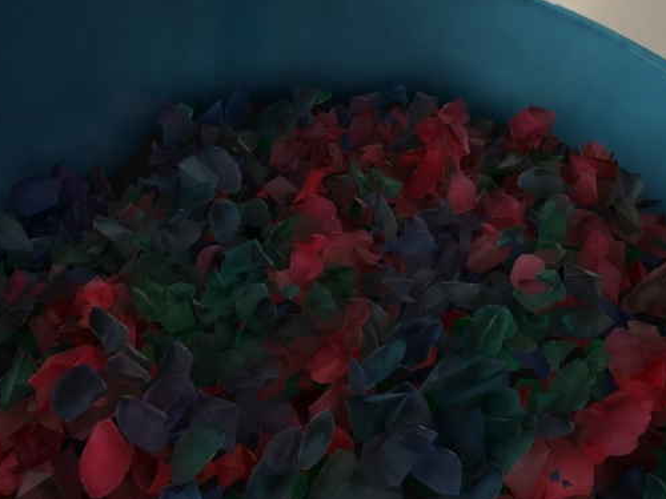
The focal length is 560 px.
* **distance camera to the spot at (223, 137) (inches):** 4.3
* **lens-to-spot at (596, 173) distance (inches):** 4.1
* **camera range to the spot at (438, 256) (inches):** 3.6
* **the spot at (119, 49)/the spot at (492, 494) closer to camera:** spot at (492, 494)
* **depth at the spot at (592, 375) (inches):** 3.1
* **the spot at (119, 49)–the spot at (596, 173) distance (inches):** 3.8
